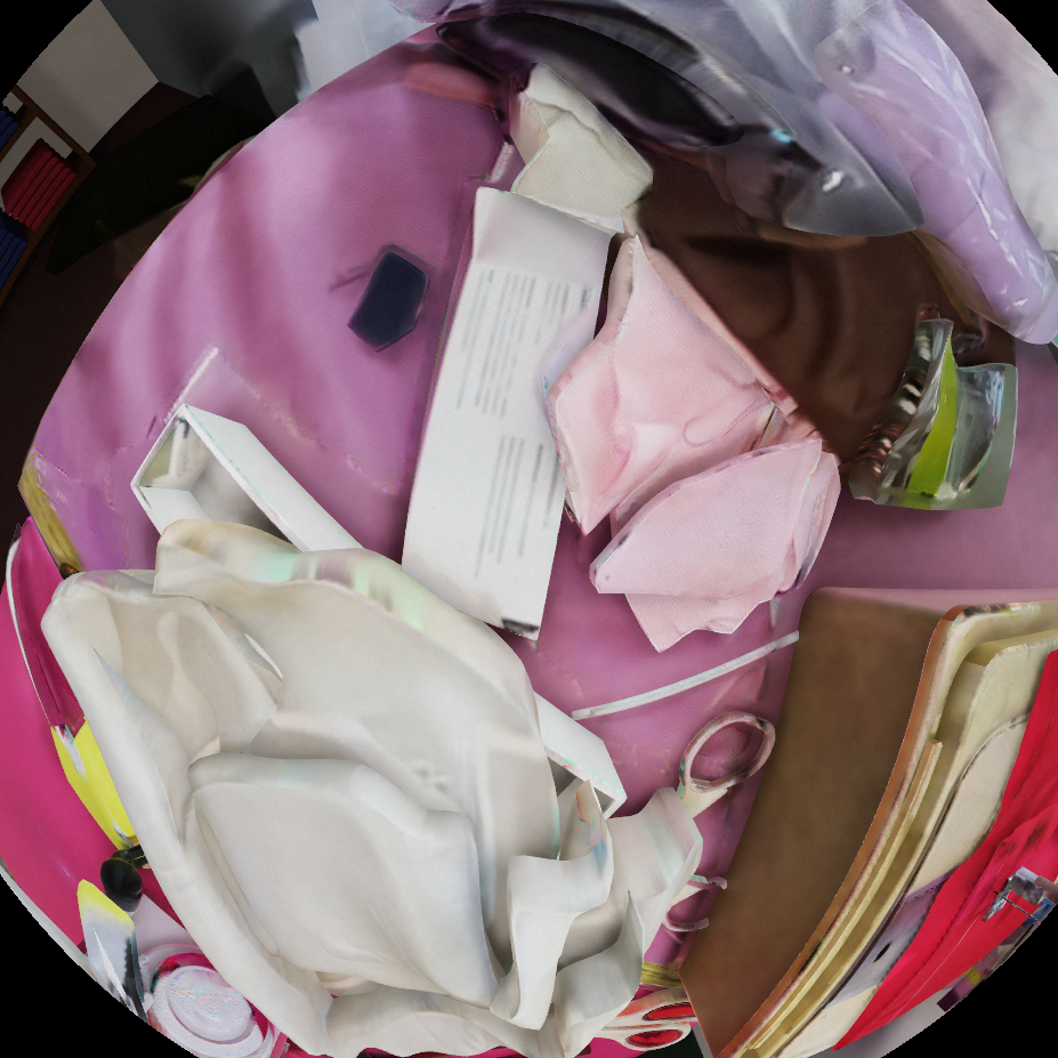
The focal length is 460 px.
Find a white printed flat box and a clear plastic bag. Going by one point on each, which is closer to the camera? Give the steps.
White printed flat box: pixel (500, 446), depth ≈ 12.8 cm
Clear plastic bag: pixel (759, 46), depth ≈ 6.1 cm
Depths: 6.1 < 12.8
Closer: clear plastic bag
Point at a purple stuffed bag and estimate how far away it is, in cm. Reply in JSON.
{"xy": [1006, 293], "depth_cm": 8.5}
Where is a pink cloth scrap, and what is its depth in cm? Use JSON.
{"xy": [639, 392], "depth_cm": 11.4}
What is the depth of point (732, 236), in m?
0.10
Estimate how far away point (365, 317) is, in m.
0.15
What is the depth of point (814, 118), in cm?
6.9
